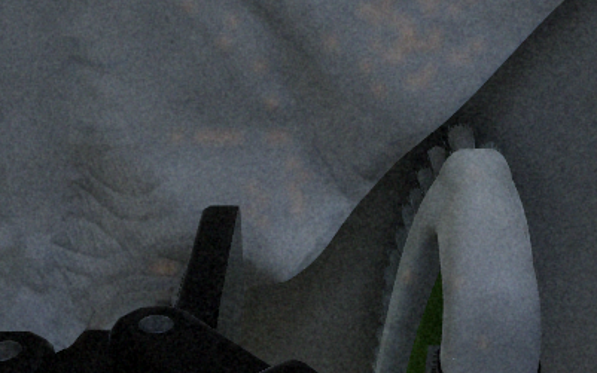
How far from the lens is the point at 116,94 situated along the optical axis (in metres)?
0.202

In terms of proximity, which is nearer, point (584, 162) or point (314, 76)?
point (314, 76)

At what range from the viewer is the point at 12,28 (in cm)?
20.2

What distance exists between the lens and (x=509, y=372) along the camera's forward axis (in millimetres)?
167

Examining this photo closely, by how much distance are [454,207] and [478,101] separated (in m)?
0.040

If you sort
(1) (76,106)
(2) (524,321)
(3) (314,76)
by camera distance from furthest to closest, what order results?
(1) (76,106) → (3) (314,76) → (2) (524,321)

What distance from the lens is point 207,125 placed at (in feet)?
0.653

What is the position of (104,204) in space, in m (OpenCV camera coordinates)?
(-0.048, 0.004, 0.217)

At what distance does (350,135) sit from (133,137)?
52mm

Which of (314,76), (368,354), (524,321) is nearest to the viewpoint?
(524,321)

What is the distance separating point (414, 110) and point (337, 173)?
2.5 cm

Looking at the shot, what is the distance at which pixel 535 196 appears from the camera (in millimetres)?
223

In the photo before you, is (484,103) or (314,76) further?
(484,103)

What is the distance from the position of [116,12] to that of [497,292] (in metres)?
0.102

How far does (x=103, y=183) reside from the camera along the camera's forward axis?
0.215 metres

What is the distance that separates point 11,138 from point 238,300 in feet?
0.304

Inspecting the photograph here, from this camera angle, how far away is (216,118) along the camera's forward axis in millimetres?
198

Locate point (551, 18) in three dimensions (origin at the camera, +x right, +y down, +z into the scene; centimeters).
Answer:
(5.8, -3.9, 19.9)

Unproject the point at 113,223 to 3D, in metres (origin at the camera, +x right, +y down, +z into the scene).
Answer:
(-0.046, 0.009, 0.217)

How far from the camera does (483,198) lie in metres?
0.179

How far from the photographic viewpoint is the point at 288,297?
9.46 inches
